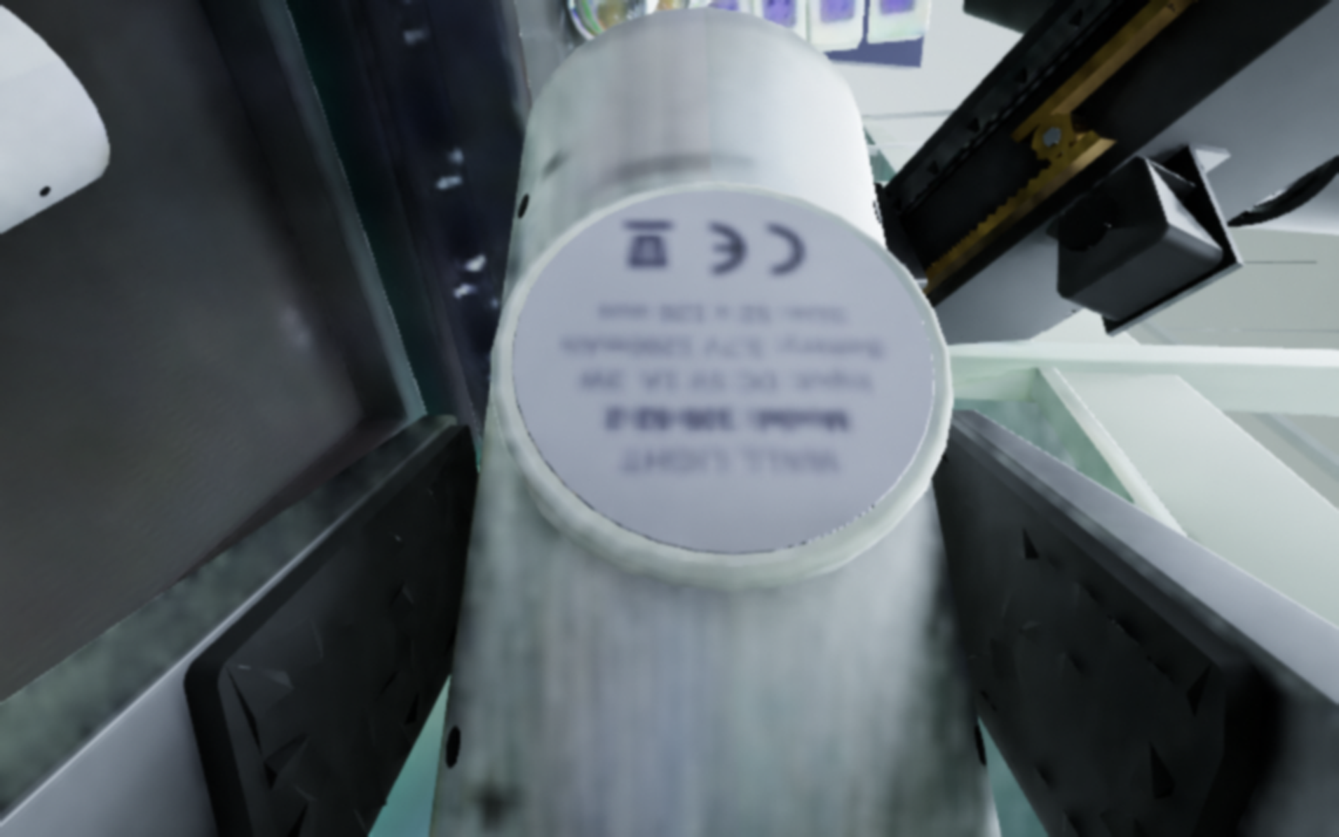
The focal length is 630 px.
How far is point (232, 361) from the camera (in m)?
0.265
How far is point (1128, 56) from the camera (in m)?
0.136
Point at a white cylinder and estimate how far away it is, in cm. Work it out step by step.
Position in the image: (768, 609)
Opposite edges: (484, 421), (950, 421)
Apparent span = 950 − 484 = 466 px
Actual span ≈ 3.7 cm
Distance = focal length × actual span / apparent span = 630 × 3.7 / 466 = 5.0 cm
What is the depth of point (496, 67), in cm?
28.8
